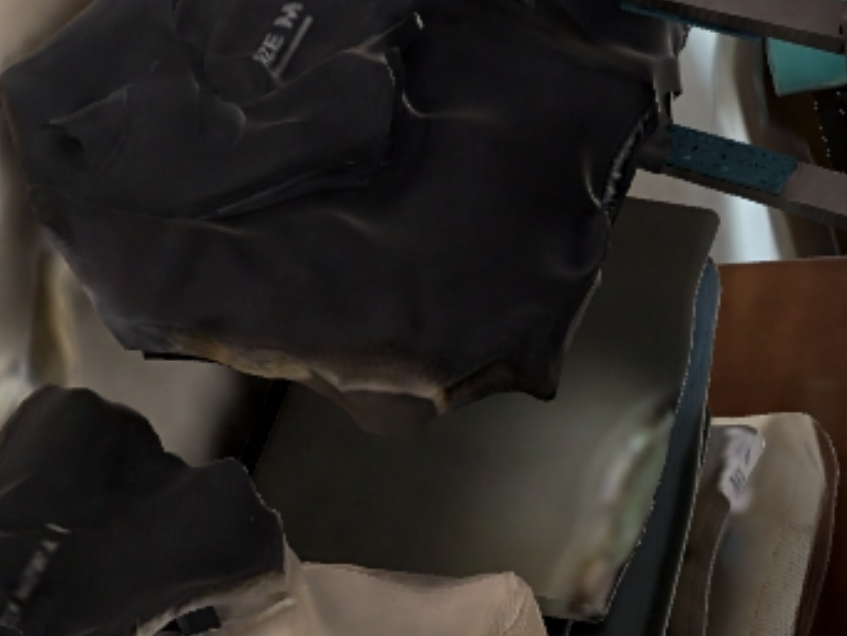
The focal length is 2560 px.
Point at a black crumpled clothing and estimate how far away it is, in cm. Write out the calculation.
Pixel: (254, 207)
Opposite edges: (86, 7), (630, 184)
Span in the image = √((630 − 86)² + (184 − 7)²) = 572 px
True span ≈ 19.9 cm
Distance from the camera = focal length × true span ÷ span in the image = 2560 × 19.9 ÷ 572 = 89.1 cm
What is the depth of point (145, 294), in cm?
82.4
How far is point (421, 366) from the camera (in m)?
0.812
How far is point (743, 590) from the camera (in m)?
0.998
